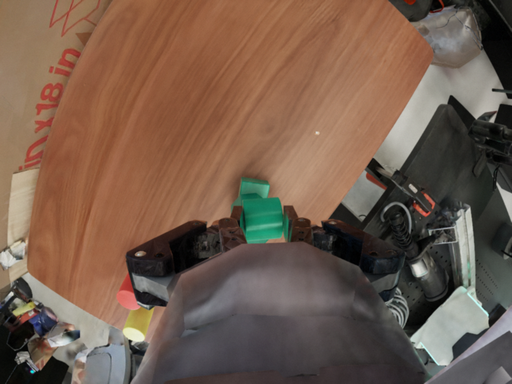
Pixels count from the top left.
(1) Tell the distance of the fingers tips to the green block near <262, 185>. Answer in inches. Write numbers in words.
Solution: Two inches.
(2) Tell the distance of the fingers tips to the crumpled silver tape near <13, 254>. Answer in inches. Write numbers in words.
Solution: Fifteen inches.
